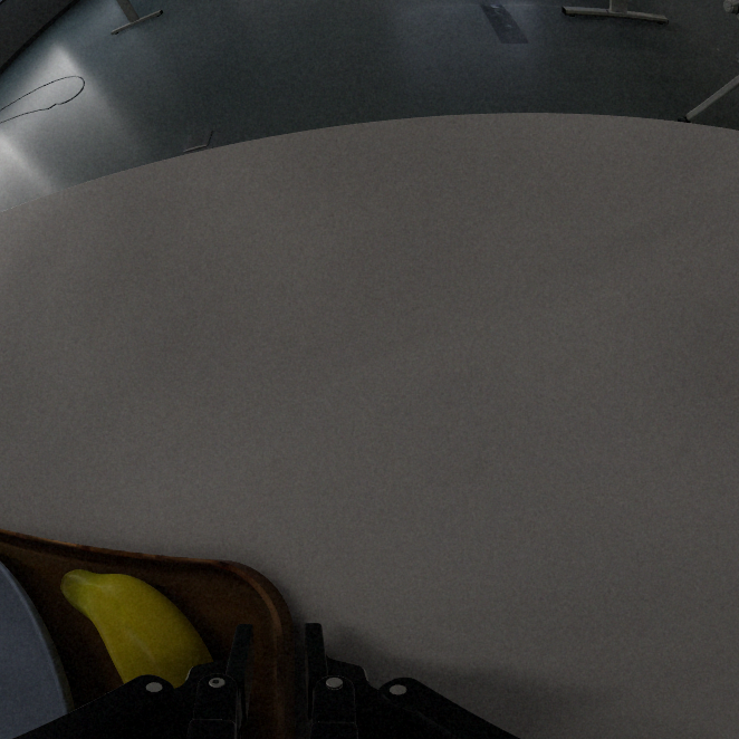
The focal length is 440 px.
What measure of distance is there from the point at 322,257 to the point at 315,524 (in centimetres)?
14.5

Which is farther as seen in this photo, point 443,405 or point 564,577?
point 443,405

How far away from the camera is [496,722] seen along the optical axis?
14.2 cm

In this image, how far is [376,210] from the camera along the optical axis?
0.828 feet

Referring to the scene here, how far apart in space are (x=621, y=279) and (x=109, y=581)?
29.5cm

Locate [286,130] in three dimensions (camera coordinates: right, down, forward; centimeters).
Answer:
(-28.4, -88.8, 144.2)

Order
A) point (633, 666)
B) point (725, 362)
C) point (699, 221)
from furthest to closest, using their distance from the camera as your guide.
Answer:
point (699, 221)
point (725, 362)
point (633, 666)

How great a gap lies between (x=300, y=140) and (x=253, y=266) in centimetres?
11.7

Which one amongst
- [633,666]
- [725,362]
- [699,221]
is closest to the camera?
[633,666]

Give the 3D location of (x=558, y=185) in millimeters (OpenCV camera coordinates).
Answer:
(121, -108, 240)

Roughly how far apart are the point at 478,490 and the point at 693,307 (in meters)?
0.16

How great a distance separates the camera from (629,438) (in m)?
0.18

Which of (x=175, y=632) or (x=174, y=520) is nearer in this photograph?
(x=175, y=632)

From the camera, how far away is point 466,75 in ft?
4.67

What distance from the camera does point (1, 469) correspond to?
0.728ft

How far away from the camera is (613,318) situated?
0.20 meters

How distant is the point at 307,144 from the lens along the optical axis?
288 mm

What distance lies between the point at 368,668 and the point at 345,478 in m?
0.09

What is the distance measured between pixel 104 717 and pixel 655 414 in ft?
0.79

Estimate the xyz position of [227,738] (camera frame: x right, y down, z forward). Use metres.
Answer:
(-0.029, 0.091, 0.077)

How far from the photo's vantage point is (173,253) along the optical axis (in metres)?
0.27

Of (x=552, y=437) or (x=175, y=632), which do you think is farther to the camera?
(x=552, y=437)

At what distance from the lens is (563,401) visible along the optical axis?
7.60 inches
